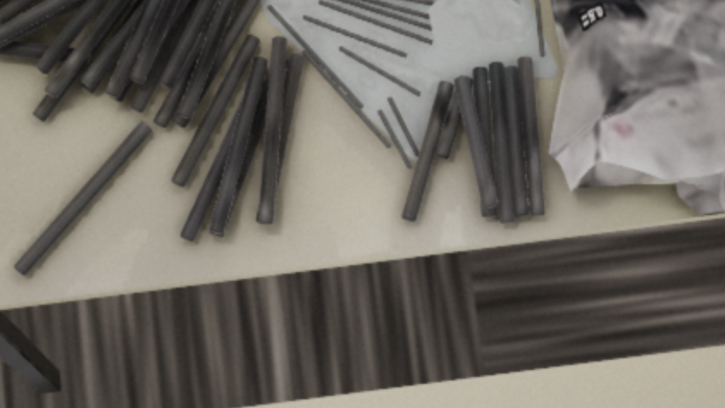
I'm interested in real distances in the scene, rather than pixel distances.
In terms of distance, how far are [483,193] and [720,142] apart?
171mm

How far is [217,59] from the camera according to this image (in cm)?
177.9

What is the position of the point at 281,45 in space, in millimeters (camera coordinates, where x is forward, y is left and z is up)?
(1771, 58, 114)

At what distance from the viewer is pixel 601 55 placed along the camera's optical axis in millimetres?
1770

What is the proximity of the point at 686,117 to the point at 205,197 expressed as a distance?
0.346 m

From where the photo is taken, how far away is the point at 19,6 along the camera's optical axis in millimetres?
1769

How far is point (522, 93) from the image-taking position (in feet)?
5.818

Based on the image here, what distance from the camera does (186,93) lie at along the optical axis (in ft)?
5.792

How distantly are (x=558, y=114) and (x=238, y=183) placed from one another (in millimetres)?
235

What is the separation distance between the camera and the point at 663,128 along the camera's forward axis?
5.694 feet

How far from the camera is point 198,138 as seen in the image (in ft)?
5.798

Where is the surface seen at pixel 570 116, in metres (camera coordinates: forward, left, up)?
(1.765, -0.149, 0.063)

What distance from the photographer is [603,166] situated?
68.16 inches

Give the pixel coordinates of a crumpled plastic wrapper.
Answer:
[646, 133]

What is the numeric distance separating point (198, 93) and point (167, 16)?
6.0cm
